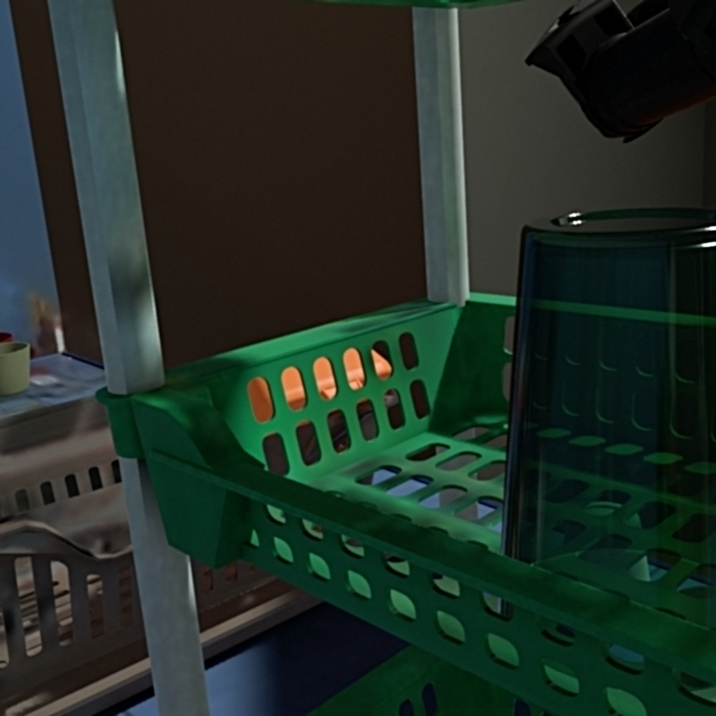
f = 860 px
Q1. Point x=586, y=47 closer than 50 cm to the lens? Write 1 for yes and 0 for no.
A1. 0

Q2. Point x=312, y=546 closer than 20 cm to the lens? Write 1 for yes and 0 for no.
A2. 0

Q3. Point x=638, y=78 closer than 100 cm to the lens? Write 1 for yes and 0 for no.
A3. 1

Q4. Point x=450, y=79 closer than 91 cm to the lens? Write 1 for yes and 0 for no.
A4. 1

